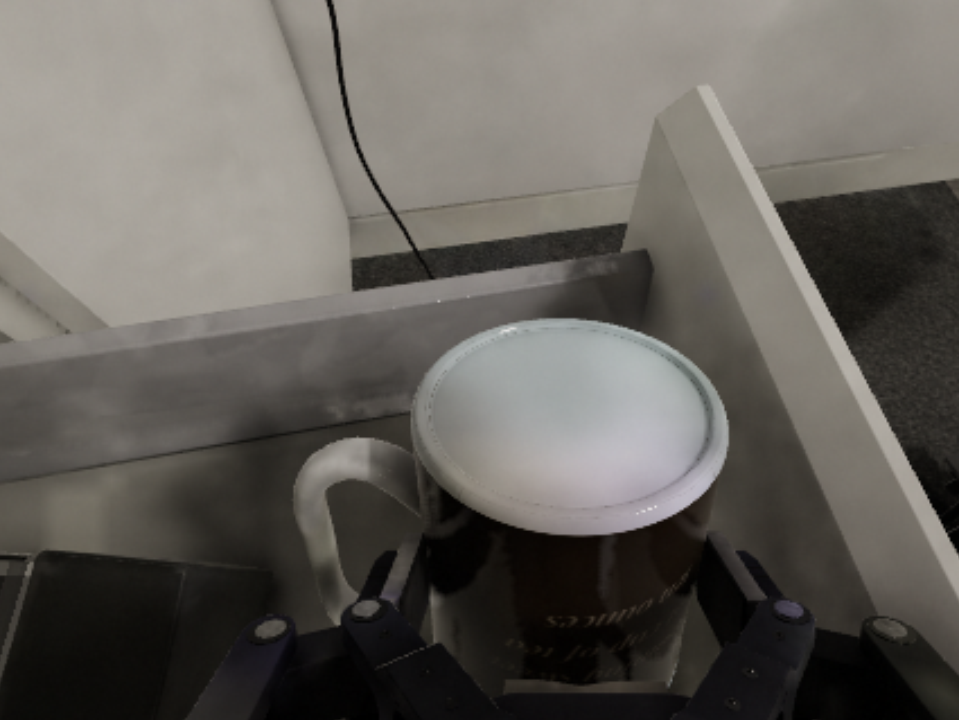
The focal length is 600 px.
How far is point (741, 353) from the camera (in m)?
0.197
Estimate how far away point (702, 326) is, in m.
0.224
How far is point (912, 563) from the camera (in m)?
0.146
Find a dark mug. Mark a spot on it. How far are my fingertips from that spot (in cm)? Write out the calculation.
Where the fingertips would meet: at (561, 545), depth ≈ 18.8 cm
Dark mug: at (522, 466), depth ≈ 14.4 cm
Ahead = object depth - fingertip depth = 14.4 - 18.8 = -4.4 cm
Right of the fingertips ≈ -1.2 cm
Down from the fingertips ≈ -3.5 cm
Straight-line distance = √(ahead² + right² + down²) = √((-4.4)² + (-1.2)² + (-3.5)²) = 5.7 cm
